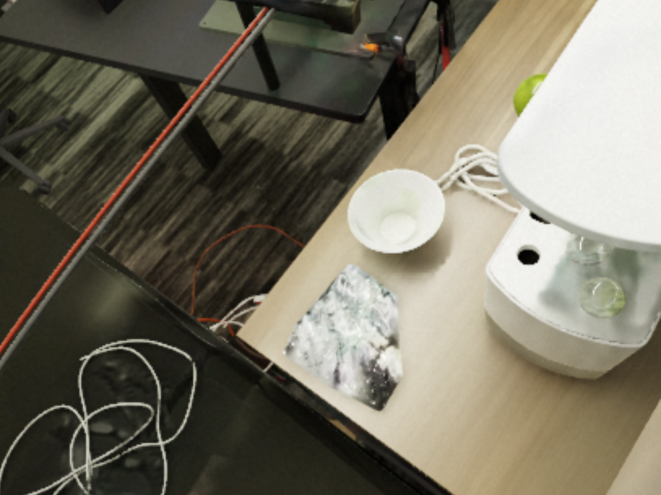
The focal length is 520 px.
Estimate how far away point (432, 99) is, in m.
0.778
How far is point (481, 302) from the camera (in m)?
0.631
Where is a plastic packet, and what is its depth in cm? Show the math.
Position in the image: (338, 336)
Endpoints: (326, 386), (390, 290)
Apparent span = sqrt((390 - 326)^2 + (386 - 290)^2) = 115 px
Actual span: about 14.3 cm
Depth = focal length * actual span / apparent span = 520 * 14.3 / 115 = 64.7 cm
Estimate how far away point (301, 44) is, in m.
1.106
